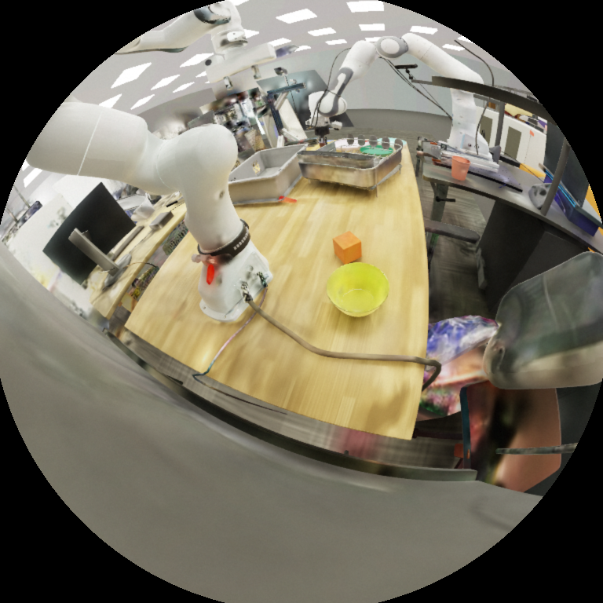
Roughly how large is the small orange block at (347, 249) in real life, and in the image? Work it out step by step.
Physical span ≈ 7.1 cm
Edges: (341, 234), (353, 260)
Span in pixels = √((353 - 341)² + (260 - 234)²) = 29 px
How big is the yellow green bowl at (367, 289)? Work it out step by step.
Physical span ≈ 11.6 cm
Edges: (337, 308), (377, 268)
Span in pixels = √((377 - 337)² + (308 - 268)²) = 57 px
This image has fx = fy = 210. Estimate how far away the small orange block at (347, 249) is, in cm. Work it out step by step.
Distance = focal length × physical span / span in pixels = 210 × 7.1 / 29 = 51.4 cm
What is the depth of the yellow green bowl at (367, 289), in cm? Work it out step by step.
Distance = focal length × physical span / span in pixels = 210 × 11.6 / 57 = 42.7 cm
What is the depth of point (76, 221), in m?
0.588
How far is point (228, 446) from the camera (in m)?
0.303
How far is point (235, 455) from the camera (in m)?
0.266
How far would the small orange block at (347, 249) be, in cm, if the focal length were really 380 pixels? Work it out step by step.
Distance = focal length × physical span / span in pixels = 380 × 7.1 / 29 = 93.0 cm
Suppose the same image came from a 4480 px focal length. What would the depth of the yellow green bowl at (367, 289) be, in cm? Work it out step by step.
Distance = focal length × physical span / span in pixels = 4480 × 11.6 / 57 = 911.7 cm
